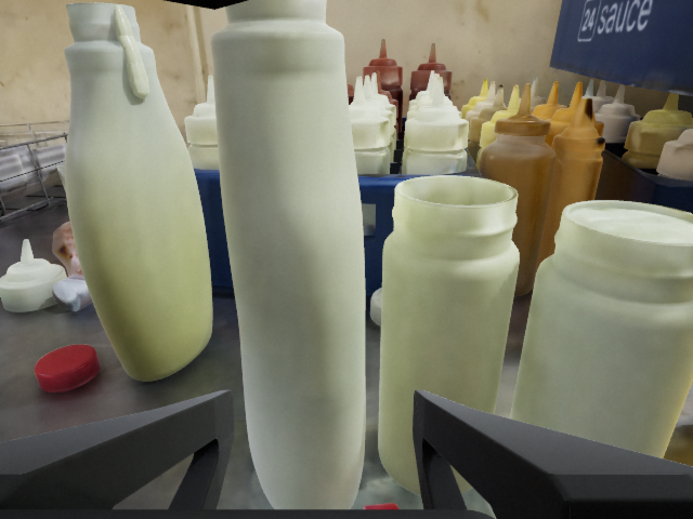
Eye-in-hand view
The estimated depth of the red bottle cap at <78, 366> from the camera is 299 mm.
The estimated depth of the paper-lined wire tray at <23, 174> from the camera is 611 mm.
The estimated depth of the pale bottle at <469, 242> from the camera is 166 mm.
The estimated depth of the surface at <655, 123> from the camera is 402 mm.
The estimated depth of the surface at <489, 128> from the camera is 418 mm.
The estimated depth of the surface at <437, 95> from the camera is 375 mm.
